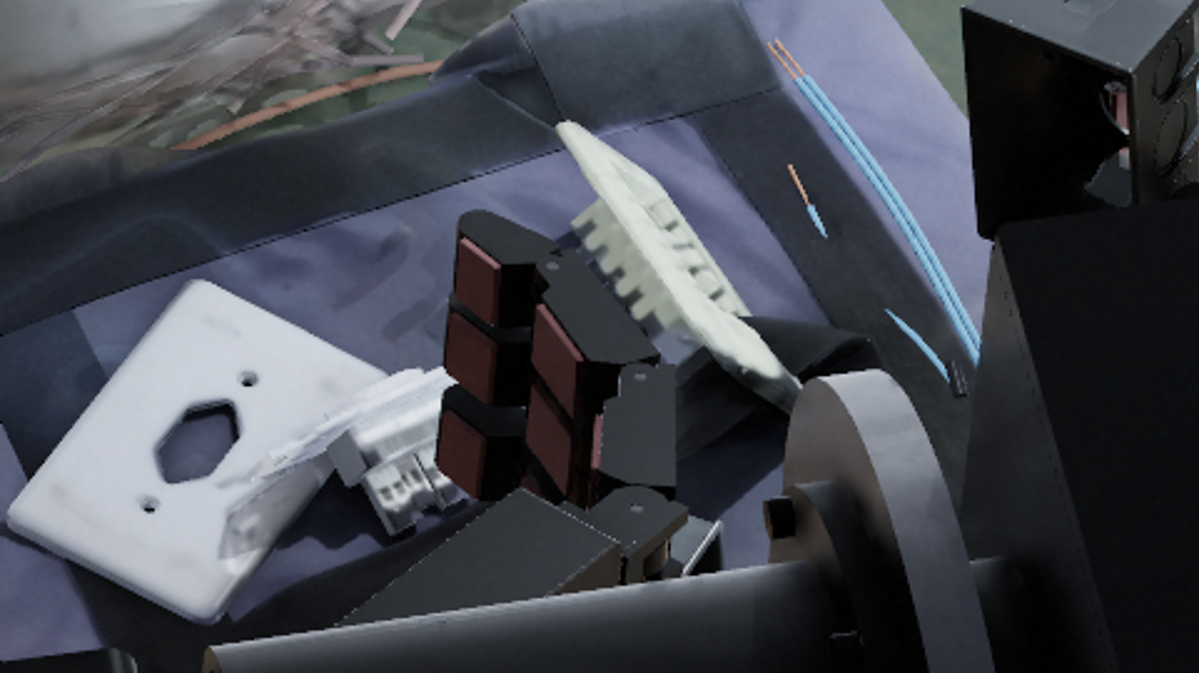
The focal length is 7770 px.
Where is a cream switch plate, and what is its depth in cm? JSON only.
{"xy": [656, 262], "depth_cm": 258.6}
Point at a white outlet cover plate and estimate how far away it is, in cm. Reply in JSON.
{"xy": [208, 557], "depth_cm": 256.7}
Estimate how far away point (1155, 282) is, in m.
1.83
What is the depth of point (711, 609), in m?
1.83
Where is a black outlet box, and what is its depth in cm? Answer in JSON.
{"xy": [1043, 145], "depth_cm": 246.8}
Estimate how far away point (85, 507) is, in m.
2.57
